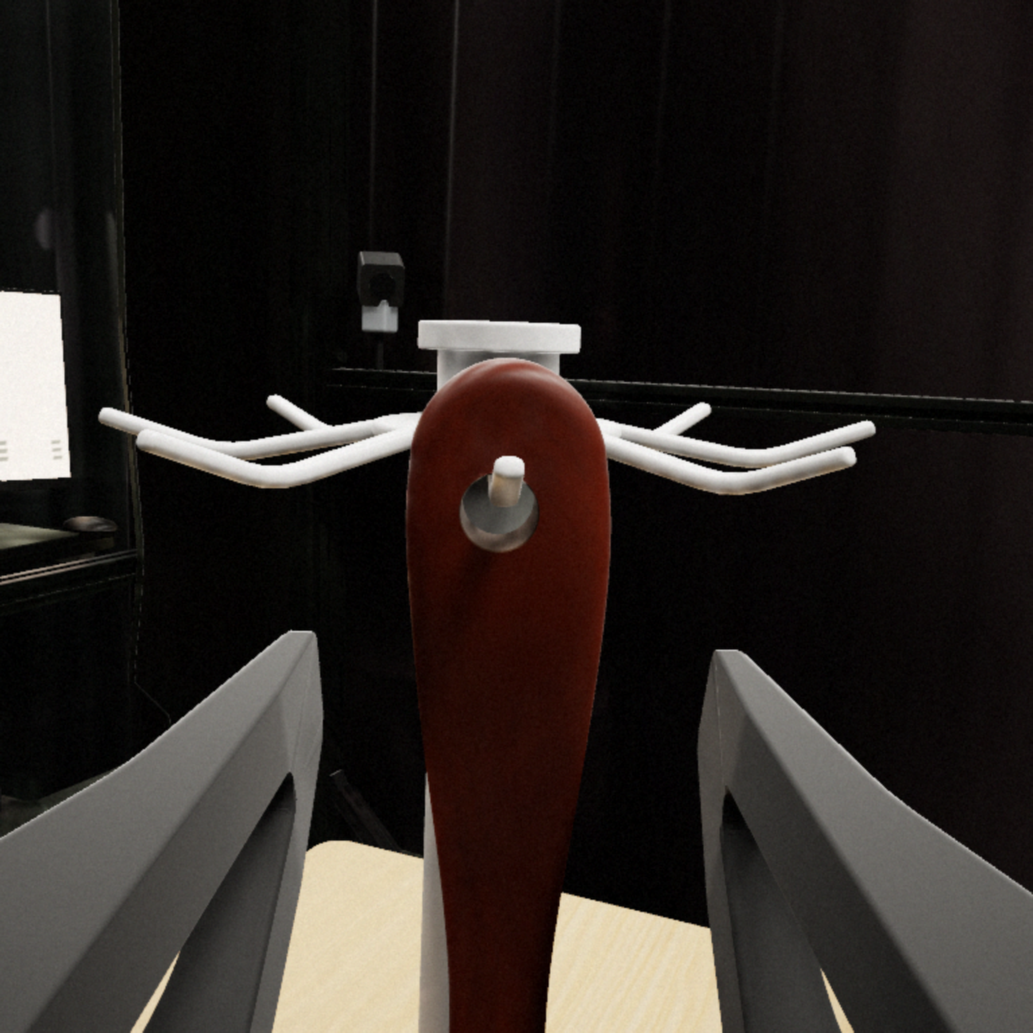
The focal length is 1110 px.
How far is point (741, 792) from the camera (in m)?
0.099
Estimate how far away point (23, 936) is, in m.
0.061
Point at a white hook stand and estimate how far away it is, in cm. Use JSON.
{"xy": [378, 443], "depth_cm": 15.6}
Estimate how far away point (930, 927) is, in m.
0.066
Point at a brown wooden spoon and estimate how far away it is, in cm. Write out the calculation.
Position in the image: (495, 814)
Edges: (418, 695), (594, 695)
Span in the image = 594 - 418 = 176 px
Actual span ≈ 2.1 cm
Distance from the camera = focal length * actual span / span in the image = 1110 * 2.1 / 176 = 13.2 cm
